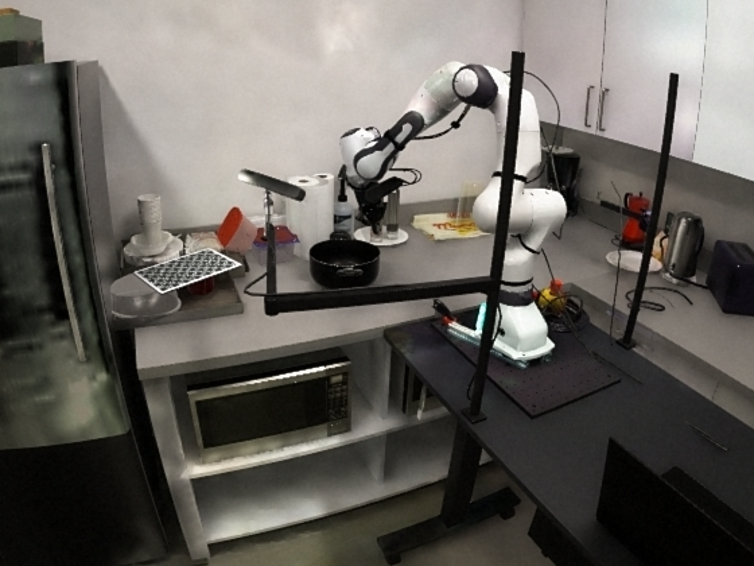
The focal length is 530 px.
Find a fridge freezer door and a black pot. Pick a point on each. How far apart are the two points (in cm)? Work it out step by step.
Fridge freezer door: pixel (20, 489), depth ≈ 124.3 cm
Black pot: pixel (349, 256), depth ≈ 195.0 cm
Offset in the image plane ≈ 121.1 cm
Depth offset = 195.0 − 124.3 = 70.7 cm
Straight-line distance = √(offset in the image plane² + depth offset²) = √(121.1² + 70.7²) = 140.2 cm
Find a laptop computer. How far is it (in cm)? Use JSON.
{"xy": [741, 555], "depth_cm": 46.2}
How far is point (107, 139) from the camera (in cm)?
179.7
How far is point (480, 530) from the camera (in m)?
1.791
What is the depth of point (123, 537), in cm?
143.5
